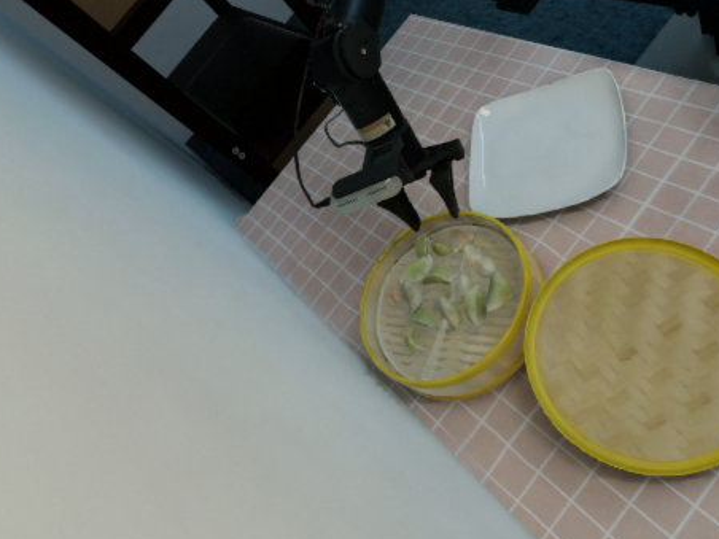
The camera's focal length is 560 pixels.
[INFO] the white plate @ <552, 167> width estimate: 23.8cm.
[INFO] the yellow rimmed bamboo steamer basket @ <466, 382> vs the white plate @ <552, 167> farther: The white plate.
[INFO] depth of the green dumpling @ <478, 299>: 73.7cm.
